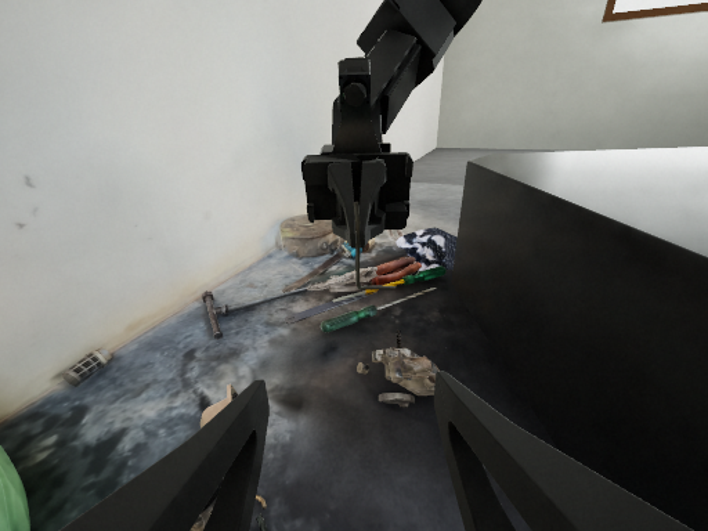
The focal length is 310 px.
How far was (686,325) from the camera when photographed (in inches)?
6.79

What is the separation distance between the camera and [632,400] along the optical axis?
207mm

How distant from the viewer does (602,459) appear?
0.771 ft

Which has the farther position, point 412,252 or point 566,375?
point 412,252

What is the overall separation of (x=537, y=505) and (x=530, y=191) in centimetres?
31.7

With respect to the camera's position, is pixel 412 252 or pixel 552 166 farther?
pixel 412 252

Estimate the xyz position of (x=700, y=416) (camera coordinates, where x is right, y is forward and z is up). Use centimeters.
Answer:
(18.5, 16.8, -8.1)

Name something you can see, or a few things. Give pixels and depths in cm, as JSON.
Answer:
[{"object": "rusty brown metal strip", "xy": [339, 255], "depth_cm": 76.5}, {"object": "green screwdriver", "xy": [410, 280], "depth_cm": 62.3}, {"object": "beige mesh filter", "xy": [75, 378], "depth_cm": 40.6}, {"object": "long screwdriver", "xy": [336, 320], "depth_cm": 50.4}]

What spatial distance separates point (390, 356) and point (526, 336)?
5.68 inches

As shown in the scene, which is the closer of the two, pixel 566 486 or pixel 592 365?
pixel 566 486

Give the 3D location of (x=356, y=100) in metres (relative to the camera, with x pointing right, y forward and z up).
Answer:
(0.002, 0.248, 0.131)

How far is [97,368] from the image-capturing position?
43.1 centimetres

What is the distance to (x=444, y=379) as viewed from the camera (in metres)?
0.095

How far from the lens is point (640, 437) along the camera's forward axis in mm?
203

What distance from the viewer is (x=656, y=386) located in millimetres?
191

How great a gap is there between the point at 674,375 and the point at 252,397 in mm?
233

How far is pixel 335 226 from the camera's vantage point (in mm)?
287

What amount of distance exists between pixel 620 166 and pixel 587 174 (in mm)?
83
